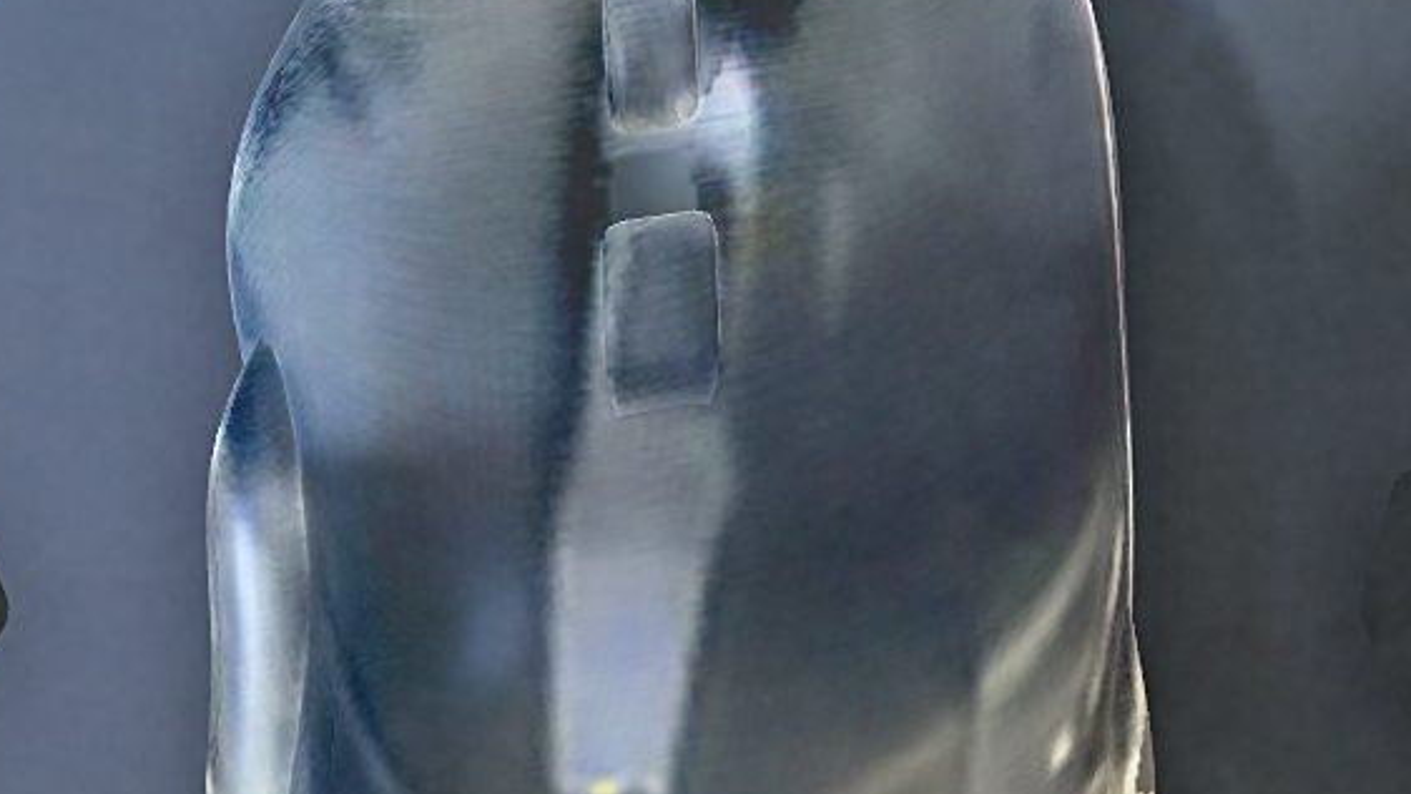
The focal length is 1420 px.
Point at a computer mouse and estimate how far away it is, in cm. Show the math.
Location: (696, 353)
Opposite edges: (224, 418), (1129, 418)
Apparent span = 1129 - 224 = 905 px
Actual span: about 5.9 cm
Depth = focal length * actual span / apparent span = 1420 * 5.9 / 905 = 9.3 cm
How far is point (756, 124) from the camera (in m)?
0.096
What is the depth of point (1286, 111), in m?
0.132
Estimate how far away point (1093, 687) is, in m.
0.089
